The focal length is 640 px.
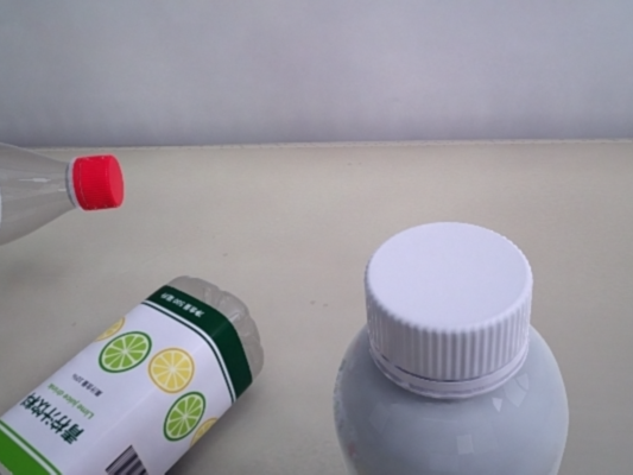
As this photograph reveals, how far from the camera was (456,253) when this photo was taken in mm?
151

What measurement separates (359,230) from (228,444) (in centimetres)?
18.1

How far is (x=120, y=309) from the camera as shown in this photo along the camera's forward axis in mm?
414

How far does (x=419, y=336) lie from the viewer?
13.6cm

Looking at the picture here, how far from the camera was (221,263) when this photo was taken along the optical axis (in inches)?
17.25

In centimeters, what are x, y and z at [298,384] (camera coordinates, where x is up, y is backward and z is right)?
(-7.9, -34.7, -1.0)

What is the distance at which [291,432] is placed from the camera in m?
0.32

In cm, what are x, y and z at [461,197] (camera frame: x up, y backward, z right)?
(2.9, -46.2, 10.5)

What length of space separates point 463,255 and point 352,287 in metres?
0.25

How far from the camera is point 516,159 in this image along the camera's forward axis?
49.3 cm

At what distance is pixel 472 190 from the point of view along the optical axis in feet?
1.53

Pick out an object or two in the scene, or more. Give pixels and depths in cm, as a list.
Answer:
- clear soda bottle [17, 192]: 34.3 cm

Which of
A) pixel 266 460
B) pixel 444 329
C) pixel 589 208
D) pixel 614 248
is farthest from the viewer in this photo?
pixel 589 208

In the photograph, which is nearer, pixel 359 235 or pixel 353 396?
pixel 353 396

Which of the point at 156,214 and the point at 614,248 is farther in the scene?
the point at 156,214

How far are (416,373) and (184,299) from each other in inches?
7.81

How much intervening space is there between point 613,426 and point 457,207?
194 mm

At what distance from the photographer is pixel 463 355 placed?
137 millimetres
